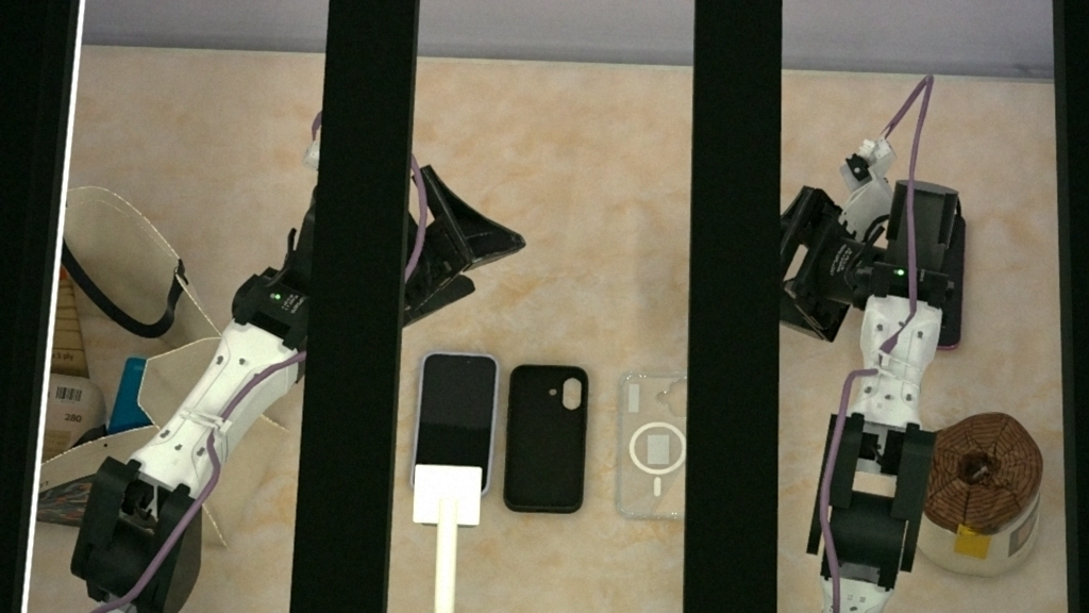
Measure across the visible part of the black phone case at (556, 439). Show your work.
True size ≈ 7.5 cm
Edge pixels: (506, 437), (585, 441)
Apparent size = √((585 − 506)² + (441 − 437)²) = 79 px
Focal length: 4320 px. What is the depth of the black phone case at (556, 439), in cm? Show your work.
Distance = focal length × true size ÷ apparent size = 4320 × 7.5 ÷ 79 = 410.1 cm
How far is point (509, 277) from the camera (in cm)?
418.3
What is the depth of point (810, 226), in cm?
389.2
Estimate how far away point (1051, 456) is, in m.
4.10
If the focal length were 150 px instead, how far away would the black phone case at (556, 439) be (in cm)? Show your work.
Distance = focal length × true size ÷ apparent size = 150 × 7.5 ÷ 79 = 14.2 cm
